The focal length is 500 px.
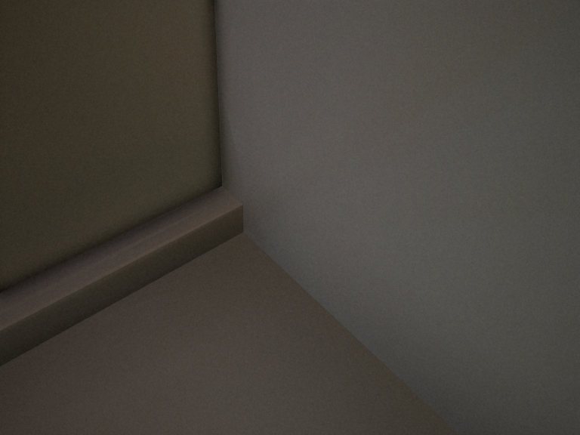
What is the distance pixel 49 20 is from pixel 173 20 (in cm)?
4.4

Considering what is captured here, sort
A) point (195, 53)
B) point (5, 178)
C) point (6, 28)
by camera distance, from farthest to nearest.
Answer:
point (195, 53) → point (5, 178) → point (6, 28)

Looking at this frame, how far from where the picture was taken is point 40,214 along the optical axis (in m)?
0.193

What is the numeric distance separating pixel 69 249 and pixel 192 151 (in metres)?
0.067

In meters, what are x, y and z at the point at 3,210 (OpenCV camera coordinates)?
(-0.104, -0.003, 0.181)

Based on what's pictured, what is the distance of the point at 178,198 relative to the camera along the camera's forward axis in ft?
0.784

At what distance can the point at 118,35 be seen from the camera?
17.2cm

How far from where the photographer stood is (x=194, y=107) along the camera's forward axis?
0.699 ft

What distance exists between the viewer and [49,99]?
16.9 cm

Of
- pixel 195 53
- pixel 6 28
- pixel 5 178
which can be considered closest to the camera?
pixel 6 28

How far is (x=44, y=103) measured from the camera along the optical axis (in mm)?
169

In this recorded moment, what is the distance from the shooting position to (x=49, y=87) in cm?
16.7

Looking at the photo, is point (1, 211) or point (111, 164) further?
point (111, 164)

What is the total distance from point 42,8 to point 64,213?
80 millimetres

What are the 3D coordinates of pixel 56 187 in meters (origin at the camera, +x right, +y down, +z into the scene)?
(-0.089, -0.011, 0.191)

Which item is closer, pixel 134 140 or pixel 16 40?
pixel 16 40

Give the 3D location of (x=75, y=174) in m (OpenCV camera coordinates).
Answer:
(-0.083, -0.016, 0.193)

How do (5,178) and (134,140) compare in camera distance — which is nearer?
(5,178)

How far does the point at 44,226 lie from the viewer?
19.7 centimetres

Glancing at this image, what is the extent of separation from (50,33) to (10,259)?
90 mm

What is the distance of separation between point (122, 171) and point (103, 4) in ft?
0.223

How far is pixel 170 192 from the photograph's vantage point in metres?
0.233

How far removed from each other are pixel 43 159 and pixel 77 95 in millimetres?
27
